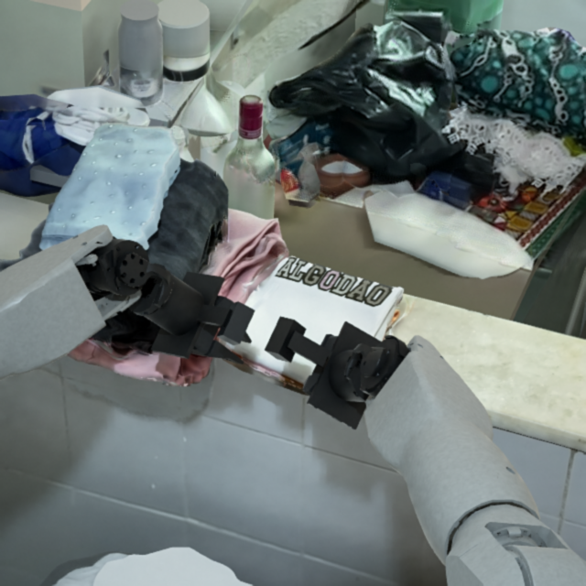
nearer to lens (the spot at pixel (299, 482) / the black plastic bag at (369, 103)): The spot at pixel (299, 482).
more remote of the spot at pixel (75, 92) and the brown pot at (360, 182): The brown pot at (360, 182).
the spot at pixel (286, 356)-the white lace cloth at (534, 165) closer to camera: The spot at pixel (286, 356).
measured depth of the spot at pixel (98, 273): 7 ft.
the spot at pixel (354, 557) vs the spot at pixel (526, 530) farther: The spot at pixel (354, 557).
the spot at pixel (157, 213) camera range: 8 ft.
